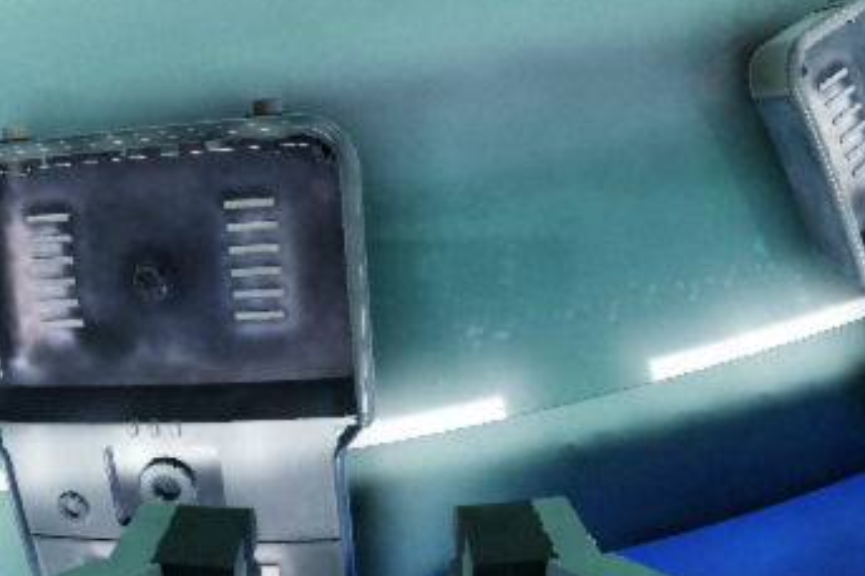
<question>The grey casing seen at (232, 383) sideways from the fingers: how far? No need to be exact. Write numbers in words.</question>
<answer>left three centimetres</answer>
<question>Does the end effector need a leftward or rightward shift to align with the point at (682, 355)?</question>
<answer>right</answer>
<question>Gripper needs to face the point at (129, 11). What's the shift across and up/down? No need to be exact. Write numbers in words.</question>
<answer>left six centimetres; up nine centimetres</answer>
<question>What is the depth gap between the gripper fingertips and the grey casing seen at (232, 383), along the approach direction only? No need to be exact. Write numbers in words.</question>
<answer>seven centimetres</answer>
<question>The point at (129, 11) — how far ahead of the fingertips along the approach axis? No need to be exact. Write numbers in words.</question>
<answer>eight centimetres</answer>
